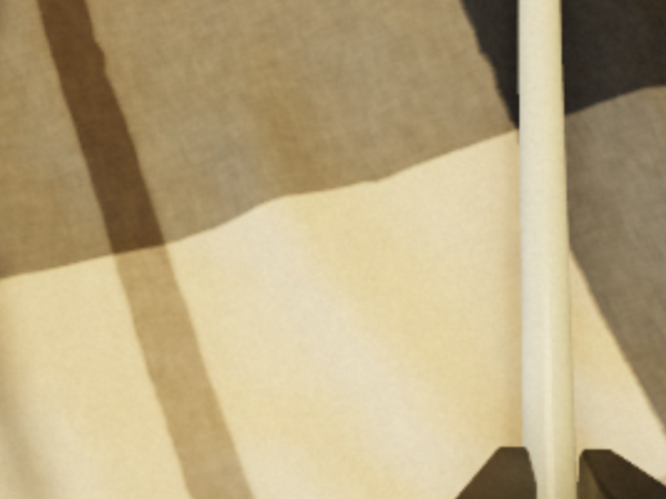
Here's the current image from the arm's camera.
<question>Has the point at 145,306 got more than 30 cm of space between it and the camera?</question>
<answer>No.</answer>
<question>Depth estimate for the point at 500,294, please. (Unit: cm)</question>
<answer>About 14.7 cm from the camera.</answer>
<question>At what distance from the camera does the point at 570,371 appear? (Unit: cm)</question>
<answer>Maybe 10.4 cm.</answer>
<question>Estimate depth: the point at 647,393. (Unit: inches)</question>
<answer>It's about 5.4 in away.</answer>
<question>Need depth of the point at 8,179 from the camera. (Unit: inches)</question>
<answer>Approximately 6.3 in.</answer>
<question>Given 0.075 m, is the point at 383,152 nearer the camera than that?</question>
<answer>No.</answer>
